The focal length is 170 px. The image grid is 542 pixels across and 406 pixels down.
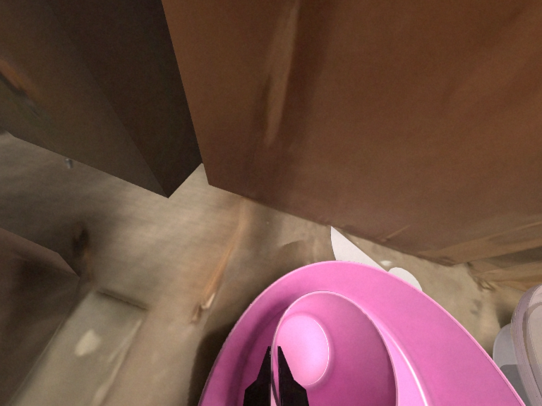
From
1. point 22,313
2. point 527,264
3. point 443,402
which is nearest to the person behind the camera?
point 22,313

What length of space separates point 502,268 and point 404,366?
20.9cm

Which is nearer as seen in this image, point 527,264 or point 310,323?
point 310,323

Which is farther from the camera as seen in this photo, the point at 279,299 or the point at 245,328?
the point at 279,299

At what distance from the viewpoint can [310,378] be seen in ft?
0.491

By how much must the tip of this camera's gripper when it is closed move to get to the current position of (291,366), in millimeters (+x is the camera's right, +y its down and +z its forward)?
(16, 49, 38)

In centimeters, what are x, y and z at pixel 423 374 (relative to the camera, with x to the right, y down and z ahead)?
(16.9, 19.0, 18.9)

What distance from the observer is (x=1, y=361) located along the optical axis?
5.46 inches

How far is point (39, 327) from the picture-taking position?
0.162 m

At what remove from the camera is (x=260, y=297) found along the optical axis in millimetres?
149

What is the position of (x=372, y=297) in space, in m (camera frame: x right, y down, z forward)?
(0.124, 0.116, 0.209)

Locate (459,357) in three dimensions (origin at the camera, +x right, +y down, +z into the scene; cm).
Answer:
(18.0, 14.8, 16.3)

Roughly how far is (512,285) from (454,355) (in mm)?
230

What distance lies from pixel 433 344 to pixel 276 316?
0.166m

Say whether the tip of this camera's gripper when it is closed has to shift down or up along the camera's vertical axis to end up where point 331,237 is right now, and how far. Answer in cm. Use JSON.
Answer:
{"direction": "up", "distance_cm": 4.1}

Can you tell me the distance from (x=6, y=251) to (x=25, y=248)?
32 millimetres

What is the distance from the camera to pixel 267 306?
0.621 ft

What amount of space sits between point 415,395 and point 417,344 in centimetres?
4.9

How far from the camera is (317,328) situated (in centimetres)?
17.0

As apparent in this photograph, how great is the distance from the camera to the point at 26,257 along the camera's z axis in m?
0.155

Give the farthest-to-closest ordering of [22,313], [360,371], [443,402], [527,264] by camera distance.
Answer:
[527,264] > [443,402] > [22,313] > [360,371]

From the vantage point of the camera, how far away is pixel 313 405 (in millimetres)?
126

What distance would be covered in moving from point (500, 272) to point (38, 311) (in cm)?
56.7

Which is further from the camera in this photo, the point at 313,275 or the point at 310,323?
the point at 313,275

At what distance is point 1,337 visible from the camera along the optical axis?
137mm

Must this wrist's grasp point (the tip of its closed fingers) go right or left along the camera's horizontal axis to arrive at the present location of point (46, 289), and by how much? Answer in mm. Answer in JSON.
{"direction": "left", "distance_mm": 220}

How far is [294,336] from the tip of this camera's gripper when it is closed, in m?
0.063
